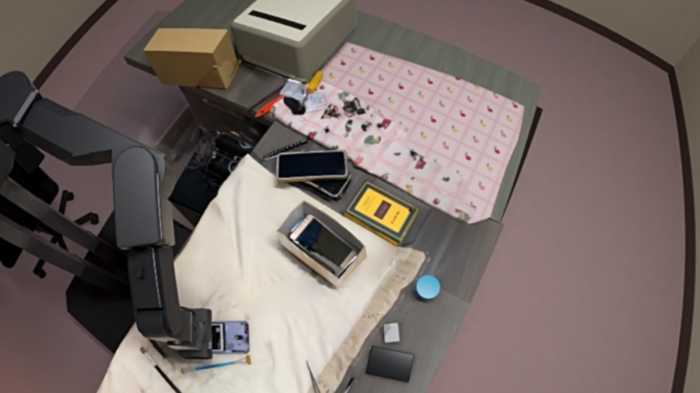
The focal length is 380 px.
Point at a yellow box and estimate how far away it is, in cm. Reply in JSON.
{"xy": [395, 216], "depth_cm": 92.7}
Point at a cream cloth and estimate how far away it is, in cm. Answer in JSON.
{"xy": [278, 310], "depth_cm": 86.2}
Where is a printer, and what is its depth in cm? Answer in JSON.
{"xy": [298, 31], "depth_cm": 95.3}
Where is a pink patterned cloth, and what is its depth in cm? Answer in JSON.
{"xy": [445, 147], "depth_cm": 104.2}
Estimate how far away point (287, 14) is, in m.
0.980
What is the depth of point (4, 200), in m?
1.168
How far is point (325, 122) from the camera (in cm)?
104.5
